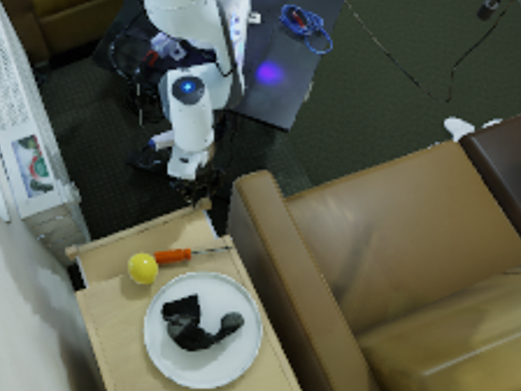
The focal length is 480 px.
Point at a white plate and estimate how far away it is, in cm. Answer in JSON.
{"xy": [224, 361], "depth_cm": 105.6}
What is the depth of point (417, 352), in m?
1.021
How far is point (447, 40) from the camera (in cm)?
234.4
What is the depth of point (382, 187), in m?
1.523
